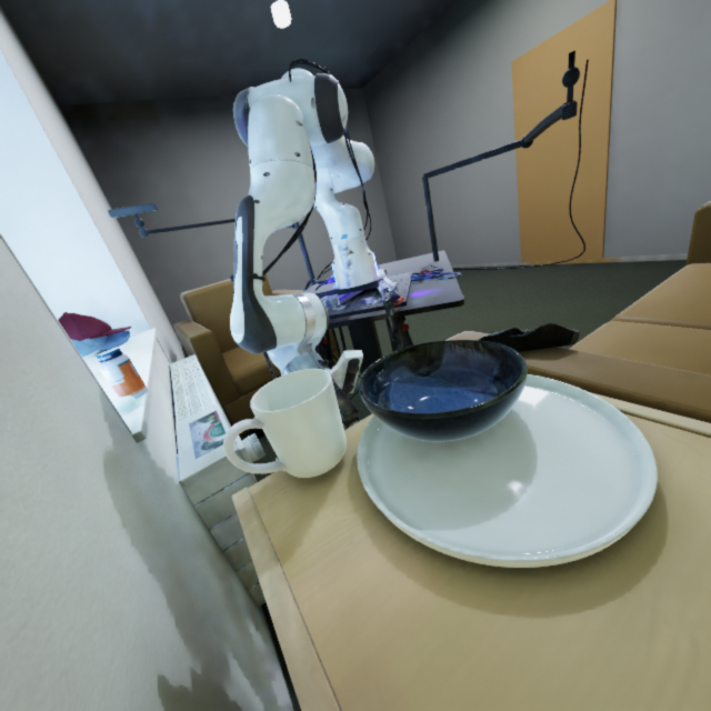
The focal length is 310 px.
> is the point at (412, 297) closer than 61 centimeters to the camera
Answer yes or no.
No.
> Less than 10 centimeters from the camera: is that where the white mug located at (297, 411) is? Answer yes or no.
No.
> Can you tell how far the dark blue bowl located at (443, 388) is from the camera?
The distance from the camera to the dark blue bowl located at (443, 388) is 41.7 centimeters.
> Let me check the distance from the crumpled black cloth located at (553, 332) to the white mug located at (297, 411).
The distance from the crumpled black cloth located at (553, 332) to the white mug located at (297, 411) is 47.3 centimeters.
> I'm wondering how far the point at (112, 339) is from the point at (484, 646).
The real-world distance between the point at (484, 646) and the point at (112, 339) is approximately 157.4 centimeters.
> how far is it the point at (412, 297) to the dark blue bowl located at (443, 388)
From the point at (412, 297) to the dark blue bowl located at (443, 388) it is 59.1 centimeters.
